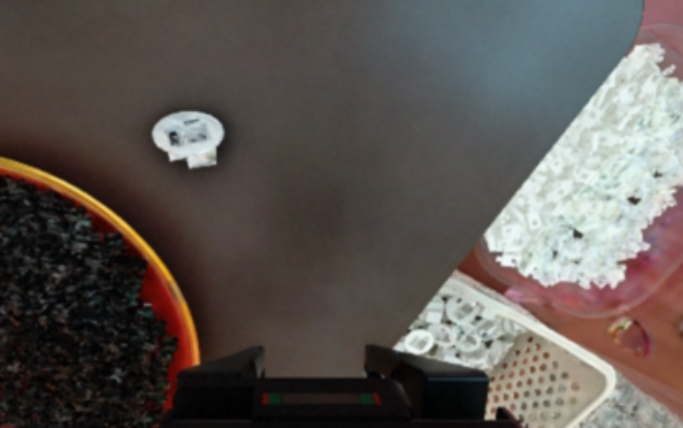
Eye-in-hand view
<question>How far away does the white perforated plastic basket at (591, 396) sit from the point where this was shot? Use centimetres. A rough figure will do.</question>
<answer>That's 43 centimetres.</answer>
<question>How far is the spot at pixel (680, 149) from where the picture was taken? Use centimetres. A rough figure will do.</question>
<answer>44 centimetres.</answer>
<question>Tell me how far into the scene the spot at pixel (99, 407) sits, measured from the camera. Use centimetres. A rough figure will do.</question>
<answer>Depth: 24 centimetres.</answer>
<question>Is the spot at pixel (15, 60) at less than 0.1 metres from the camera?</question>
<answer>no</answer>
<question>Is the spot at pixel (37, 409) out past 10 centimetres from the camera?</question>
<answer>yes</answer>
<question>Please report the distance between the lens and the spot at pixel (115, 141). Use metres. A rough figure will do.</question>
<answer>0.22 metres or so.</answer>
